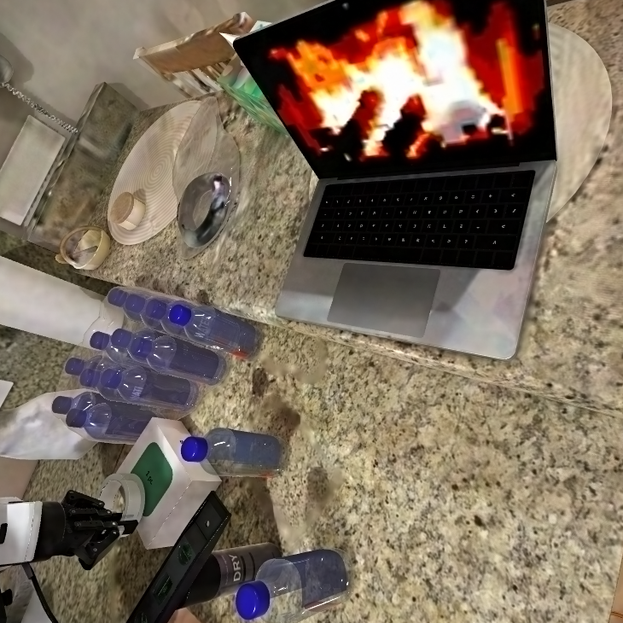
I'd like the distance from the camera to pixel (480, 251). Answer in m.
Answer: 0.446
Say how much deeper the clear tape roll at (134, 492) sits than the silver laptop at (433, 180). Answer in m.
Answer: 0.170
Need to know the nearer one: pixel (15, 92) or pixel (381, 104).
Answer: pixel (381, 104)
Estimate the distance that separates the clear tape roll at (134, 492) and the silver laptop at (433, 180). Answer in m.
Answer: 0.652
